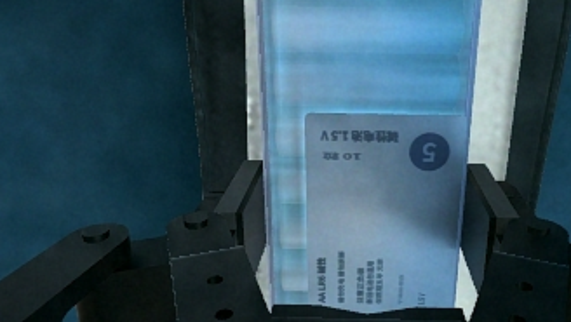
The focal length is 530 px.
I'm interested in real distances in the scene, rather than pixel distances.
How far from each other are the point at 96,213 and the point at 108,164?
0.082 ft

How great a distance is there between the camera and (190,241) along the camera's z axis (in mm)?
105

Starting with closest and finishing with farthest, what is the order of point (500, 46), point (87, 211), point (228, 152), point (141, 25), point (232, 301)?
point (232, 301), point (500, 46), point (228, 152), point (141, 25), point (87, 211)

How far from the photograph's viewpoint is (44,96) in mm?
230

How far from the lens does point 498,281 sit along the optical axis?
3.07 inches

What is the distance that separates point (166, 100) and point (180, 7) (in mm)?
38

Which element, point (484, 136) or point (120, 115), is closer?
point (484, 136)

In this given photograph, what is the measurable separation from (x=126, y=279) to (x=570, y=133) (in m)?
0.18

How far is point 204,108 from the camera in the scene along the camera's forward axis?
0.18 metres

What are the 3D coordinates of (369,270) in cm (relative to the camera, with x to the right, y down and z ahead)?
(2.4, 3.1, 14.7)

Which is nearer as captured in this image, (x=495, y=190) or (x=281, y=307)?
(x=281, y=307)

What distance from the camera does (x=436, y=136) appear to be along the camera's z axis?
0.13 meters

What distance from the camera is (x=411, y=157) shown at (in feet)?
0.44

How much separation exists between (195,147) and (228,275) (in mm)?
150

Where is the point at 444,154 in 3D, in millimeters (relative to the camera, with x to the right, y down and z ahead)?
(41, -2, 132)

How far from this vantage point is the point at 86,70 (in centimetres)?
22.4

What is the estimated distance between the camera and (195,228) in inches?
4.31
